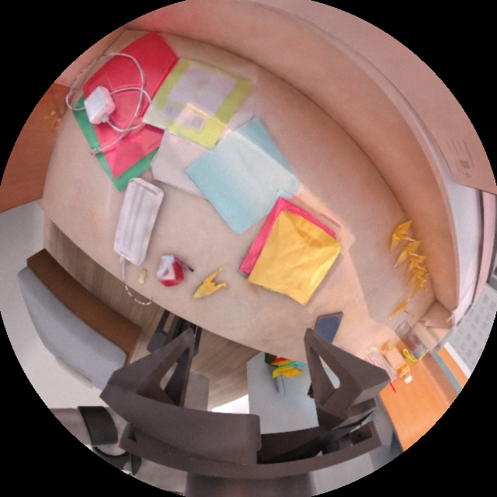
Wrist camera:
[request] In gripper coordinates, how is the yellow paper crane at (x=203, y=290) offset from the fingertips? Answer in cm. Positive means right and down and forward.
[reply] (-9.1, 8.7, 19.7)
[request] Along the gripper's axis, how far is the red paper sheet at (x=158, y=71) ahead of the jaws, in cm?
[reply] 17.5
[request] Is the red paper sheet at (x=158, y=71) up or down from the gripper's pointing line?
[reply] up
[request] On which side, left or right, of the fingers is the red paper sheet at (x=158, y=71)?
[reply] left
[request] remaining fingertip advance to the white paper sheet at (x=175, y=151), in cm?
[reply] 18.6
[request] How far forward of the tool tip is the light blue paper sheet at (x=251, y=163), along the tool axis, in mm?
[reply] 196
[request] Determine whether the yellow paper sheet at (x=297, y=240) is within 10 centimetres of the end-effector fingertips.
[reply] no
